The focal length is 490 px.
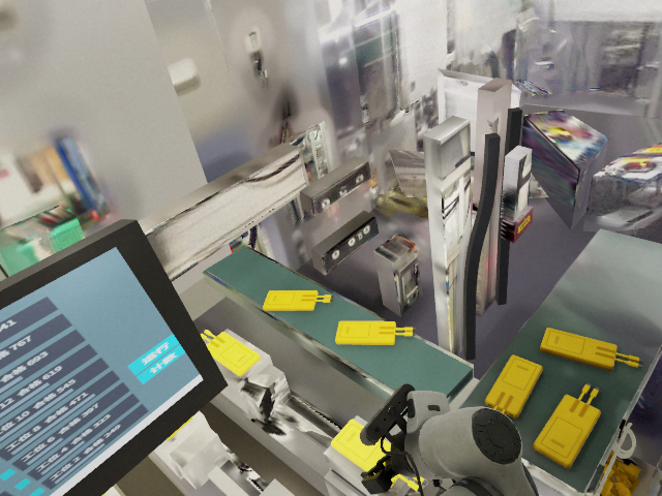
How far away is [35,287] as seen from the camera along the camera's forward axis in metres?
0.63

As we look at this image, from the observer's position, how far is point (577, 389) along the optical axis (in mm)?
994

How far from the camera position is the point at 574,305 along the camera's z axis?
117.8 cm

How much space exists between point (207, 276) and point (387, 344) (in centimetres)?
64.7

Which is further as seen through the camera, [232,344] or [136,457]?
[232,344]

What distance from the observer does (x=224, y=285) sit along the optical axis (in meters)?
1.46

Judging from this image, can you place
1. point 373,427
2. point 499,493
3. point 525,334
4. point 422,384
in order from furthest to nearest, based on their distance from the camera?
point 525,334 > point 422,384 > point 373,427 > point 499,493

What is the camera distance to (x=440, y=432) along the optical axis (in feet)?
2.21

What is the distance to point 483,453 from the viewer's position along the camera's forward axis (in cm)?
60.7

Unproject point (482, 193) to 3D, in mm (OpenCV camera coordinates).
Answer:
(299, -107, 960)

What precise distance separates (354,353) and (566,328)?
0.49m

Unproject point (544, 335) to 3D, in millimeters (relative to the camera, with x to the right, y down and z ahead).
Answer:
(482, 197, 1099)

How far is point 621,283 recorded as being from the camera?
121.1 cm

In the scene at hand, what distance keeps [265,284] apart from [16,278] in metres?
0.83

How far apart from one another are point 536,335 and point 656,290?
1.081 feet

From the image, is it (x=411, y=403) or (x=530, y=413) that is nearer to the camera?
(x=411, y=403)

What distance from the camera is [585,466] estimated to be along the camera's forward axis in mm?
868

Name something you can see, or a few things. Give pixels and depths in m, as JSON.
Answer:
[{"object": "green conveyor", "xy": [374, 366], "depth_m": 1.117}, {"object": "monitor", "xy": [145, 265], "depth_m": 0.740}]
